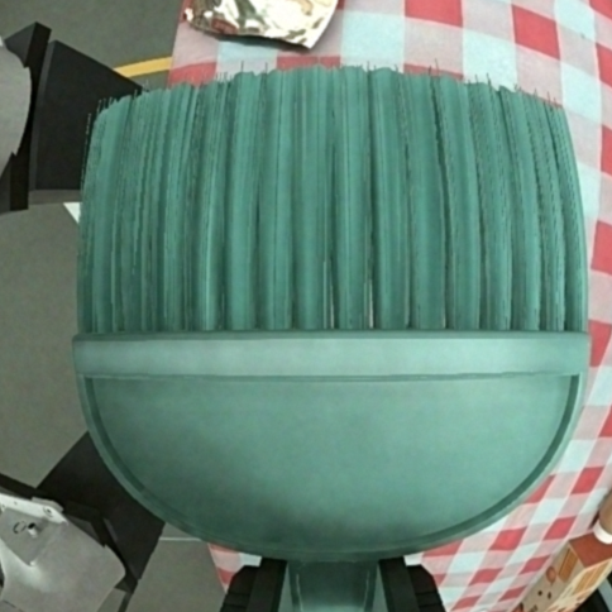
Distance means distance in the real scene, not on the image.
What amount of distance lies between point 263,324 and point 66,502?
440 mm

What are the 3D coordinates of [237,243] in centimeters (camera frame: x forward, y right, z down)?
(6.5, -1.3, -1.2)

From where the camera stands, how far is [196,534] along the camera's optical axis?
6.6cm

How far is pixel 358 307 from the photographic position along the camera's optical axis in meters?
0.06

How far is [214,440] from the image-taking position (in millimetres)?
67

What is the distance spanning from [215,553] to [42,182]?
1.334 ft

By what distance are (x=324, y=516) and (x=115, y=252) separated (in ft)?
0.24

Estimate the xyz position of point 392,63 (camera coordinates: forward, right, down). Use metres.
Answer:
(0.183, 0.052, -0.160)

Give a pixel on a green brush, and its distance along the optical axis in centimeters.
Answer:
[469, 196], 6.1 centimeters

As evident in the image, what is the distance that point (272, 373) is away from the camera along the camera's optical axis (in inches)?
2.48

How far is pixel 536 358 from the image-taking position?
2.33 inches

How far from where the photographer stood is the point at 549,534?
0.909 ft

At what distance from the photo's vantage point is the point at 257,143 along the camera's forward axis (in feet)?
0.22

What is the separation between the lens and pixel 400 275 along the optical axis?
0.06 meters

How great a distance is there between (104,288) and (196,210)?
2.7 cm

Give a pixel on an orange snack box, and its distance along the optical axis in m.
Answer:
(573, 583), 0.238 m
